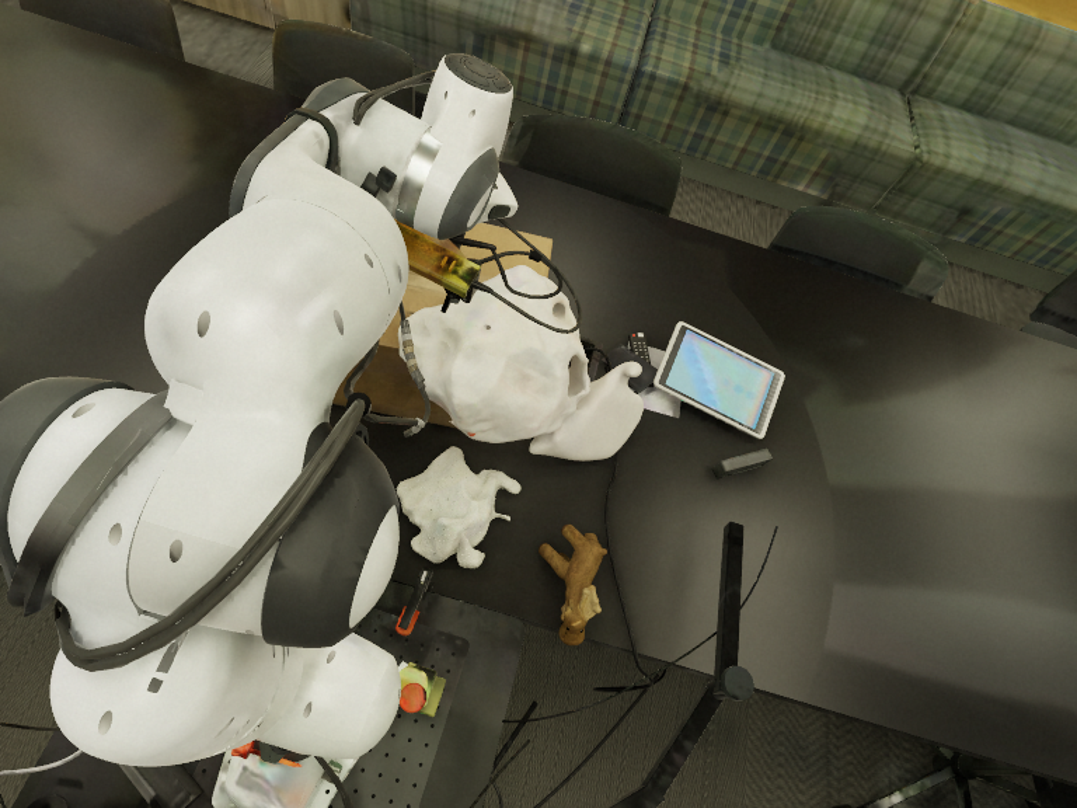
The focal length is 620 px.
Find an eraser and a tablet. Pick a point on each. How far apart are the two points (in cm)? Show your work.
Eraser: at (766, 456), depth ≈ 140.7 cm
Tablet: at (711, 386), depth ≈ 147.4 cm
Gap in the image plane ≈ 19.2 cm
Depth gap = 147.4 − 140.7 = 6.7 cm
Straight-line distance = √(gap in the image plane² + depth gap²) = √(19.2² + 6.7²) = 20.3 cm
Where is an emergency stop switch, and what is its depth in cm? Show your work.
Pixel: (417, 682)
Edges: (411, 712), (426, 667)
Apparent span = √((426 − 411)² + (712 − 667)²) = 47 px
Actual span ≈ 6.5 cm
Distance from the camera = focal length × actual span ÷ apparent span = 620 × 6.5 ÷ 47 = 85.7 cm
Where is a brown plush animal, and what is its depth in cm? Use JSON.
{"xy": [582, 557], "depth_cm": 118.5}
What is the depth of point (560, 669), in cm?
184.1
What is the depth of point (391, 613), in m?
1.002
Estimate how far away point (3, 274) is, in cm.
134.3
